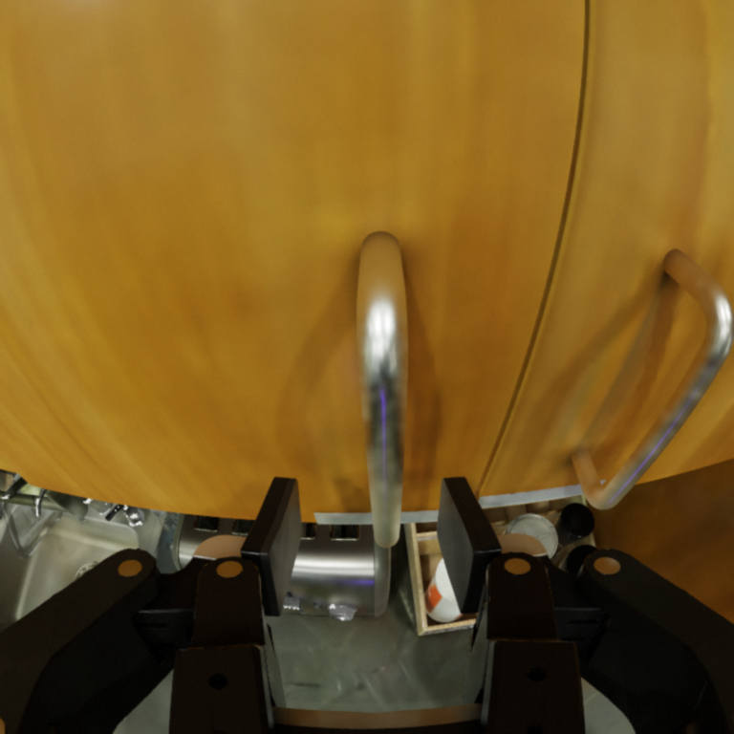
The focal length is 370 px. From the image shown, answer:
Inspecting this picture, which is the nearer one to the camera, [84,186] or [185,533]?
[84,186]

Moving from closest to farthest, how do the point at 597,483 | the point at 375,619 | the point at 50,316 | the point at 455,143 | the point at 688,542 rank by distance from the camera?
1. the point at 455,143
2. the point at 50,316
3. the point at 597,483
4. the point at 688,542
5. the point at 375,619

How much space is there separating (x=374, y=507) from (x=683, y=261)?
0.365ft

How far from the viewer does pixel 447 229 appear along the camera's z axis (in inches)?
2.99

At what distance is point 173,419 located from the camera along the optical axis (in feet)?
0.397

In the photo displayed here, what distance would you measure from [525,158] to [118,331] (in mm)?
116

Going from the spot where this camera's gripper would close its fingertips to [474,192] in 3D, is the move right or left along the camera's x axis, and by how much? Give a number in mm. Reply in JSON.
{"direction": "right", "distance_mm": 21}

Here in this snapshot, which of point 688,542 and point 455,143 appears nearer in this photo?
point 455,143

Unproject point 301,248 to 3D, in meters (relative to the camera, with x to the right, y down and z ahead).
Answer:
(-0.015, -0.026, 0.079)

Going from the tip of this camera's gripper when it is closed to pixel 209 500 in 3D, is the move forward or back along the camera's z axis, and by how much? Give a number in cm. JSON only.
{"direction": "forward", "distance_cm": 5.7}

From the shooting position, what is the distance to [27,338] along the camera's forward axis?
3.69 inches

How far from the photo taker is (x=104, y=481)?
16.2 centimetres

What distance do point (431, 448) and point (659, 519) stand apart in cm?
43.3

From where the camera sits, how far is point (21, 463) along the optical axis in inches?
6.33

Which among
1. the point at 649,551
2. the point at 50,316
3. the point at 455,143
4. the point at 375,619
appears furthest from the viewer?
the point at 375,619

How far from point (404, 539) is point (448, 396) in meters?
0.586

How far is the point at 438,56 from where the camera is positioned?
0.166ft

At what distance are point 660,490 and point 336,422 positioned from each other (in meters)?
0.459

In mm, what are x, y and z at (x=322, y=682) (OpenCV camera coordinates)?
(-69, 491, 427)

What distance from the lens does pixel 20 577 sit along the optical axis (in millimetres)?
557

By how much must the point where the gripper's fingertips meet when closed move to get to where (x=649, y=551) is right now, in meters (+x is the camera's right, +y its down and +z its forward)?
(0.370, 0.202, 0.236)

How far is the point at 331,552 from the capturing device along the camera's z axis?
16.05 inches

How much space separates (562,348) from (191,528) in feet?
1.609

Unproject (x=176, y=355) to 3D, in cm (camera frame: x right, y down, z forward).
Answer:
(-5.7, -0.4, 10.0)

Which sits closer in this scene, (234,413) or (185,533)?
(234,413)

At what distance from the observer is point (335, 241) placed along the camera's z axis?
78mm

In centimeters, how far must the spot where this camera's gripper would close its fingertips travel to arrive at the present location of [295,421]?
3.6
